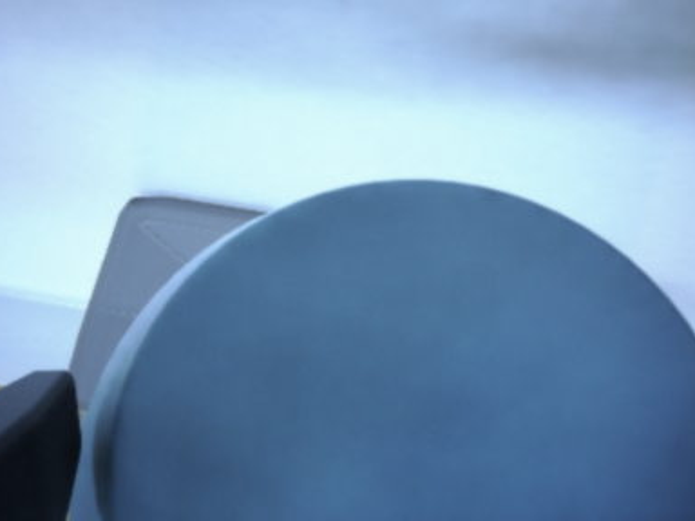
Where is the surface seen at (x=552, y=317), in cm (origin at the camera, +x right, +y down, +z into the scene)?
(2.4, 0.7, 11.1)

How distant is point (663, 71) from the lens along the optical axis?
159 mm

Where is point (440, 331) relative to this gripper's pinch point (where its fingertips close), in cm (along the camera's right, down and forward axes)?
(0.3, -0.9, 0.1)

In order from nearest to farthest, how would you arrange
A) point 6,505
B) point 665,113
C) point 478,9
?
point 6,505 → point 478,9 → point 665,113

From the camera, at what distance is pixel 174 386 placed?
0.11 metres

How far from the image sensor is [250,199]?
0.956 feet

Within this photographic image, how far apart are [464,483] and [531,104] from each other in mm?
99

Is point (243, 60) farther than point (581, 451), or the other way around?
point (243, 60)

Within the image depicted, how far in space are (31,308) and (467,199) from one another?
1.824 feet

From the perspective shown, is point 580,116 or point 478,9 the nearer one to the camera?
point 478,9

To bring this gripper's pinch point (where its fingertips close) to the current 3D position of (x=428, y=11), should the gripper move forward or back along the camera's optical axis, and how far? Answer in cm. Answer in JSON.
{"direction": "forward", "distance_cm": 4.5}

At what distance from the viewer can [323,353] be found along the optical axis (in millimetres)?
109

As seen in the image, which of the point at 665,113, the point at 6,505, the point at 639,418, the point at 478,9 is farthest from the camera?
the point at 665,113

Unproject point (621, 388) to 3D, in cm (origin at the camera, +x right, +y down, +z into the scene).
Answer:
(3.1, 1.4, 10.7)

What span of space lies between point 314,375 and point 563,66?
0.08 meters

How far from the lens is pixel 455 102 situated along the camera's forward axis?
18.8cm

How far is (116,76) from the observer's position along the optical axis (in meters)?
0.21

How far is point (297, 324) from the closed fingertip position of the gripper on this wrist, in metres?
0.02

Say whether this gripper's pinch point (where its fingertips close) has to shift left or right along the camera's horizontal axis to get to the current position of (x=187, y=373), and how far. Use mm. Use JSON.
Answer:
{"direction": "left", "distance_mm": 26}

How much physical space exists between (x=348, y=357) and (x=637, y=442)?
0.03 metres

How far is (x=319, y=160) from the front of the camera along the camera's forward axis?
0.24 meters

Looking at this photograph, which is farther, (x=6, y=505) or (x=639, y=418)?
(x=639, y=418)

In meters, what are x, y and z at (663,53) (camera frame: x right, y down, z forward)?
(0.051, -0.033, 0.153)

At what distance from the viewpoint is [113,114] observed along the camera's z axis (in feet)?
0.78

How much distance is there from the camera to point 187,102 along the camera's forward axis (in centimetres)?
21.8

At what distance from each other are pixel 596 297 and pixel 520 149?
0.10 m
